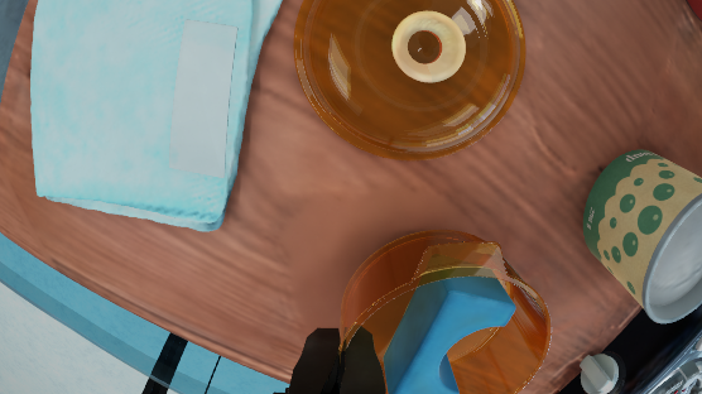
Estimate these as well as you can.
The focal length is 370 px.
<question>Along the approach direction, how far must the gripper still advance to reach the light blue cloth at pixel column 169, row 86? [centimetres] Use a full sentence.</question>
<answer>For the fingertips to be even with the light blue cloth at pixel column 169, row 86, the arm must advance 1.7 cm.</answer>
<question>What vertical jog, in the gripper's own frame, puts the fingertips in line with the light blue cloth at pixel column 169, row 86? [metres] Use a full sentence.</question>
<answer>The up/down offset of the light blue cloth at pixel column 169, row 86 from the tool axis, in the gripper's own frame, is 0.105 m up.</answer>
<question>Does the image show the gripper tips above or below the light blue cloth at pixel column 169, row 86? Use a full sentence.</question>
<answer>In the image, the gripper tips are below the light blue cloth at pixel column 169, row 86.</answer>
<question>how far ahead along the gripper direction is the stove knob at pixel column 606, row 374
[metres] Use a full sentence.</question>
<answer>Counting only the direction the gripper points, the stove knob at pixel column 606, row 374 is ahead of the jaw tips by 0.022 m.</answer>
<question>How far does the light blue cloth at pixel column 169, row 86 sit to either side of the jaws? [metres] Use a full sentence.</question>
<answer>The left/right gap between the gripper fingers and the light blue cloth at pixel column 169, row 86 measures 0.064 m left.</answer>
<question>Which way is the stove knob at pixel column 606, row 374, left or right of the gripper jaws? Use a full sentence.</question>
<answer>The side of the gripper that the stove knob at pixel column 606, row 374 is on is the right.</answer>
